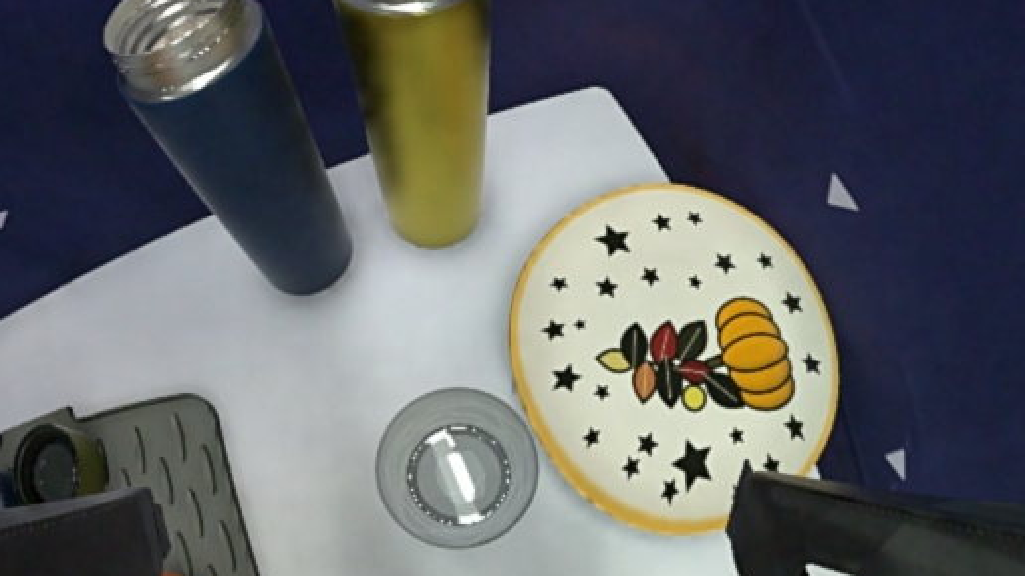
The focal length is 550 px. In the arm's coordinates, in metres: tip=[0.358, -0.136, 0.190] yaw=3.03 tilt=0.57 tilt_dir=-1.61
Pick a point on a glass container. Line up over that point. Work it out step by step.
Glass container: at (455, 461)
Spot straight below the gripper: (461, 509)
Gap right in the image ~ -0.002 m
Gap up in the image ~ 0.028 m
Image right, in the arm's axes = (cos(yaw), sin(yaw)) = (cos(3.03), sin(3.03)) = (-0.994, 0.111)
Image up, in the arm's axes = (-sin(yaw), cos(yaw)) = (-0.111, -0.994)
Move = gap right * image right + gap up * image up = -0.002 * (-0.994, 0.111) + 0.028 * (-0.111, -0.994) = (-0.001, -0.028) m
Target = tip + move = (0.358, -0.136) + (-0.001, -0.028) = (0.357, -0.164) m
Distance to move = sqrt((-0.001)**2 + (-0.028)**2) = 0.028 m
Already lined up (within 0.02 m)? 0.028 >= 0.02, so no
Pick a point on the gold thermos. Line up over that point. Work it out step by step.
Gold thermos: at (404, 90)
Spot straight below the gripper: (461, 509)
Gap right in the image ~ -0.019 m
Gap up in the image ~ 0.164 m
Image right, in the arm's axes = (cos(yaw), sin(yaw)) = (cos(3.03), sin(3.03)) = (-0.994, 0.111)
Image up, in the arm's axes = (-sin(yaw), cos(yaw)) = (-0.111, -0.994)
Move = gap right * image right + gap up * image up = -0.019 * (-0.994, 0.111) + 0.164 * (-0.111, -0.994) = (0.001, -0.165) m
Target = tip + move = (0.358, -0.136) + (0.001, -0.165) = (0.359, -0.301) m
Distance to move = sqrt(0.001**2 + (-0.165)**2) = 0.165 m
Already lined up (within 0.02 m)? 0.165 >= 0.02, so no
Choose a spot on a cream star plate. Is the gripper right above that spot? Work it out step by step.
Cream star plate: at (626, 374)
Spot straight below the gripper: (461, 509)
Gap right in the image ~ 0.102 m
Gap up in the image ~ 0.077 m
Image right, in the arm's axes = (cos(yaw), sin(yaw)) = (cos(3.03), sin(3.03)) = (-0.994, 0.111)
Image up, in the arm's axes = (-sin(yaw), cos(yaw)) = (-0.111, -0.994)
Move = gap right * image right + gap up * image up = 0.102 * (-0.994, 0.111) + 0.077 * (-0.111, -0.994) = (-0.110, -0.065) m
Target = tip + move = (0.358, -0.136) + (-0.110, -0.065) = (0.248, -0.201) m
Distance to move = sqrt((-0.110)**2 + (-0.065)**2) = 0.128 m
Lined up (within 0.02 m)? 0.128 >= 0.02, so no
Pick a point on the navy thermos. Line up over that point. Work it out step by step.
Navy thermos: at (237, 114)
Spot straight below the gripper: (461, 509)
Gap right in the image ~ -0.080 m
Gap up in the image ~ 0.140 m
Image right, in the arm's axes = (cos(yaw), sin(yaw)) = (cos(3.03), sin(3.03)) = (-0.994, 0.111)
Image up, in the arm's axes = (-sin(yaw), cos(yaw)) = (-0.111, -0.994)
Move = gap right * image right + gap up * image up = -0.080 * (-0.994, 0.111) + 0.140 * (-0.111, -0.994) = (0.064, -0.148) m
Target = tip + move = (0.358, -0.136) + (0.064, -0.148) = (0.422, -0.284) m
Distance to move = sqrt(0.064**2 + (-0.148)**2) = 0.161 m
Already lined up (within 0.02 m)? 0.161 >= 0.02, so no
